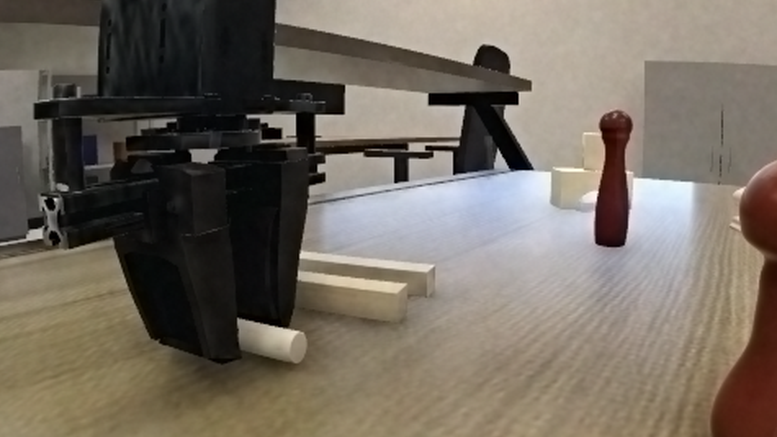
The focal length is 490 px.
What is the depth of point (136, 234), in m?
0.091
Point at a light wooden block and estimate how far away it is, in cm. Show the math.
Position in the image: (568, 185)
Endpoints: (575, 168), (575, 209)
Size in pixels = 209 - 168 = 41 px
Actual size ≈ 3.1 cm
Depth = focal length * actual size / size in pixels = 490 * 3.1 / 41 = 37.0 cm
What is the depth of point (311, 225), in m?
0.299
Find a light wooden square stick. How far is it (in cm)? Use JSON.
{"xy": [314, 297], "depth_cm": 15.5}
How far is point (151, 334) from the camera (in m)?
0.108
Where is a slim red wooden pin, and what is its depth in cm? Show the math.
Position in the image: (609, 190)
Endpoints: (610, 247), (617, 109)
Size in pixels = sqrt((617 - 610)^2 + (247 - 109)^2) = 138 px
Actual size ≈ 7.1 cm
Depth = focal length * actual size / size in pixels = 490 * 7.1 / 138 = 25.2 cm
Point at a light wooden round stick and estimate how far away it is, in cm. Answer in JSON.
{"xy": [277, 337], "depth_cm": 11.7}
